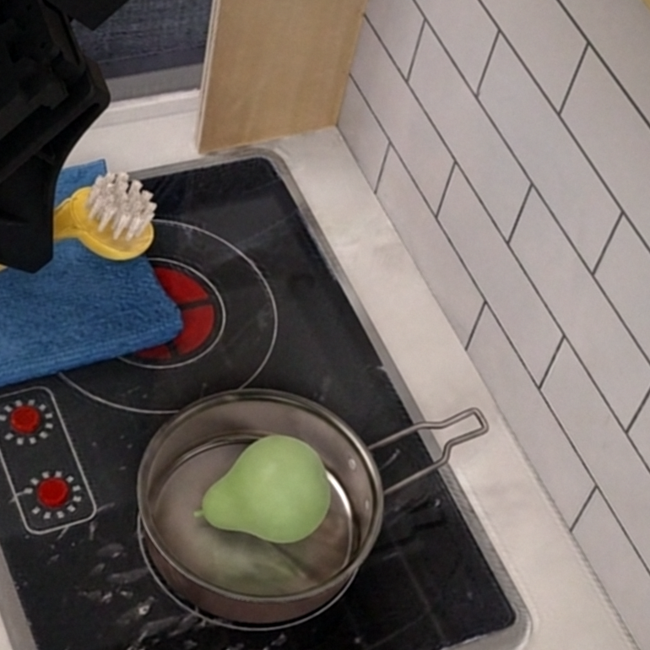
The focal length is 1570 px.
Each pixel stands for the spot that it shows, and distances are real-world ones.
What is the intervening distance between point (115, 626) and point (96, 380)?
0.115 m

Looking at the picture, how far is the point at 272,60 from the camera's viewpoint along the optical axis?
725 mm

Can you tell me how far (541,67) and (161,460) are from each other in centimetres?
21.4

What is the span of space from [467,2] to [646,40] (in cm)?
12.1

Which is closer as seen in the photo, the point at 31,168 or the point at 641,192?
the point at 641,192

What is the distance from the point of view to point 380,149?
743mm

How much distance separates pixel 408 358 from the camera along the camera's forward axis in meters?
0.700

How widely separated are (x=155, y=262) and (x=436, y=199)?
0.129m

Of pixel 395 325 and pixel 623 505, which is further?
pixel 395 325

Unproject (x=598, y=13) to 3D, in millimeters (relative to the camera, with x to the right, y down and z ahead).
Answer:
(97, -110, 556)

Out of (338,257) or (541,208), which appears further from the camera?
(338,257)

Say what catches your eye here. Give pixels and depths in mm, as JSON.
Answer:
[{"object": "yellow brush", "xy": [98, 206], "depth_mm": 656}, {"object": "green pear", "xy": [278, 472], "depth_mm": 594}]

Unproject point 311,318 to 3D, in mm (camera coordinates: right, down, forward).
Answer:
(-6, -3, 699)

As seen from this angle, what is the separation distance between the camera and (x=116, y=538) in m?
0.614

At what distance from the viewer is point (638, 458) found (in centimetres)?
59.7

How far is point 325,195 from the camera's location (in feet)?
2.471

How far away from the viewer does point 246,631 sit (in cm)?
59.9

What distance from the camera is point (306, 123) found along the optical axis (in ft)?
2.530
